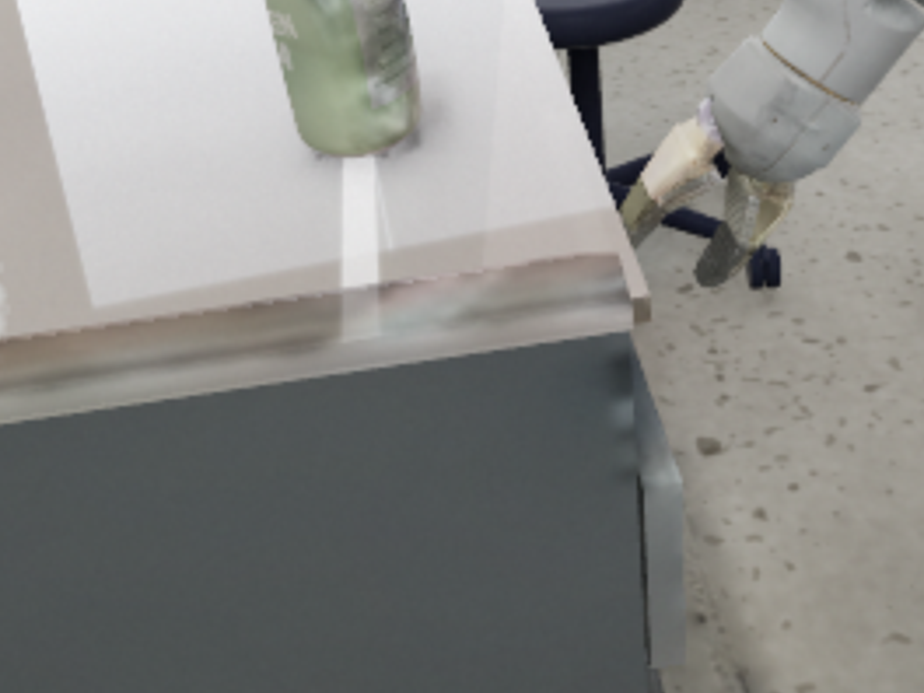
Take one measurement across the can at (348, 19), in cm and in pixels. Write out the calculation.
Actual span ~ 6.5 cm
Opposite edges: (273, 33), (405, 9)
Span in pixels = sqrt((405 - 273)**2 + (33 - 9)**2) = 134 px
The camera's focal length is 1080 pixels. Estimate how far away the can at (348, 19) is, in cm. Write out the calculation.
Depth = focal length * actual span / span in pixels = 1080 * 6.5 / 134 = 52.4 cm
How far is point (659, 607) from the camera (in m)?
0.528
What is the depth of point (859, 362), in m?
1.608
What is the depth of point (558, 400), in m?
0.449
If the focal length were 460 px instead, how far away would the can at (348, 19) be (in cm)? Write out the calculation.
Depth = focal length * actual span / span in pixels = 460 * 6.5 / 134 = 22.3 cm
